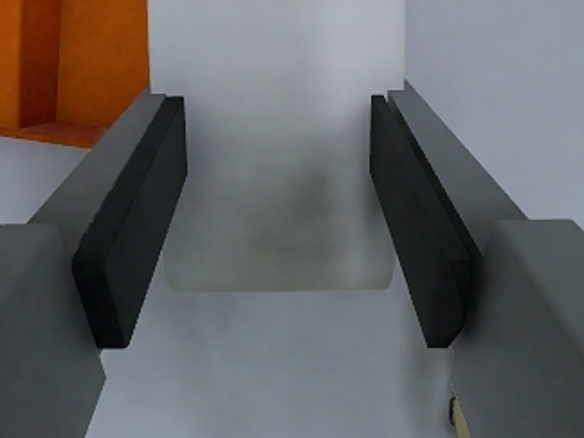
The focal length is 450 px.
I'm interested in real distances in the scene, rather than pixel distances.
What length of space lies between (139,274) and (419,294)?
3.1cm

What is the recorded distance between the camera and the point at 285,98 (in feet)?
0.238

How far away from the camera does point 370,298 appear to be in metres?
0.203

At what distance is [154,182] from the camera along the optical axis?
0.183 feet

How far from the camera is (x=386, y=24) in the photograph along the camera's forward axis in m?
0.070

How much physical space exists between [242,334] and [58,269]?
0.579 ft

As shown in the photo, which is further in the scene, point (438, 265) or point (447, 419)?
point (447, 419)

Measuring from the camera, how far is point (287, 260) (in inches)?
3.25

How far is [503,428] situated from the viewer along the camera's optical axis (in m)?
0.039

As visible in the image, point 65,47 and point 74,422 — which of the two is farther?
point 65,47

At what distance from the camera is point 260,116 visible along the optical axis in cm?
7.3

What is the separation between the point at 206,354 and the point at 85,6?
155 mm

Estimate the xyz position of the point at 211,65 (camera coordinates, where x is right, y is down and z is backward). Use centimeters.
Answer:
(-1.4, -2.6, -7.1)

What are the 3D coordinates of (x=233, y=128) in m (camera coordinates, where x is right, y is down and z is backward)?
(-0.010, -0.016, -0.074)

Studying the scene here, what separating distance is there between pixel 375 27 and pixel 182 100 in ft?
0.110

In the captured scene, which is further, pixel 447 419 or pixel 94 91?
pixel 447 419

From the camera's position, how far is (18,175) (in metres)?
0.186

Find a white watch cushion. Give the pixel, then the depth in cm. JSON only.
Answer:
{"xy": [296, 146], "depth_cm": 7.5}
